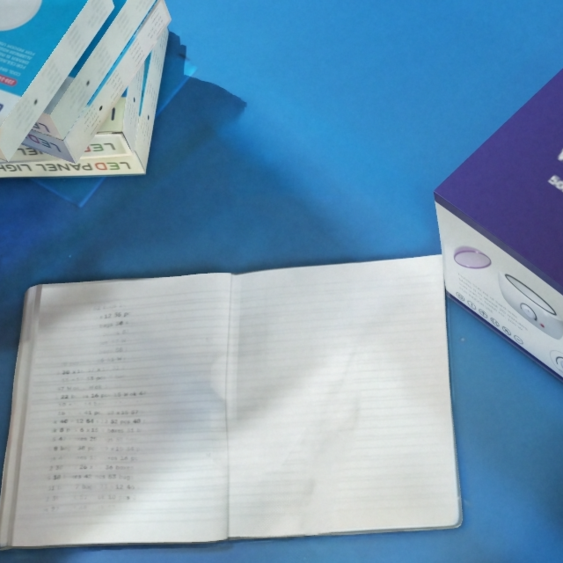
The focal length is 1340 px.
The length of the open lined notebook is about thirty-eight centimetres.
